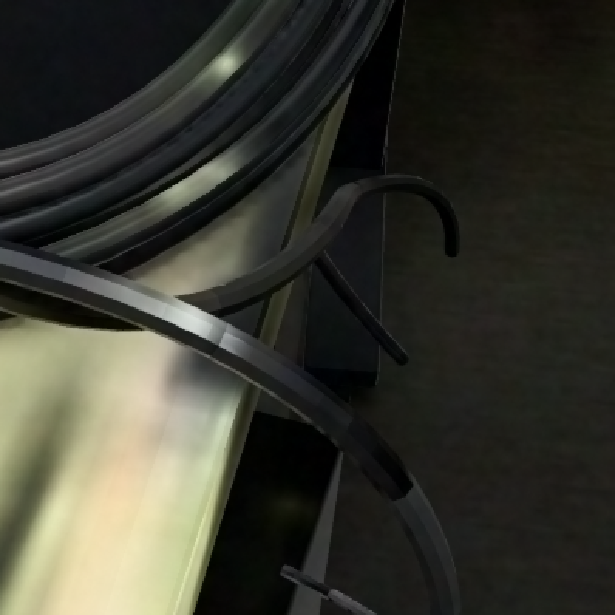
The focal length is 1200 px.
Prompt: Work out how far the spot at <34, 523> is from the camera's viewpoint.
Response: 19.8 cm

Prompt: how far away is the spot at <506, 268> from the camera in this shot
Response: 127.4 cm

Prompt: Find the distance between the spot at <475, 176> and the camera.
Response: 135.4 cm

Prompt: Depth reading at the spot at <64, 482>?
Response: 20.3 cm

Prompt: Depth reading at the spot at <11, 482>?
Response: 20.2 cm

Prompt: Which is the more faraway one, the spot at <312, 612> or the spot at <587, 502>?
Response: the spot at <587, 502>

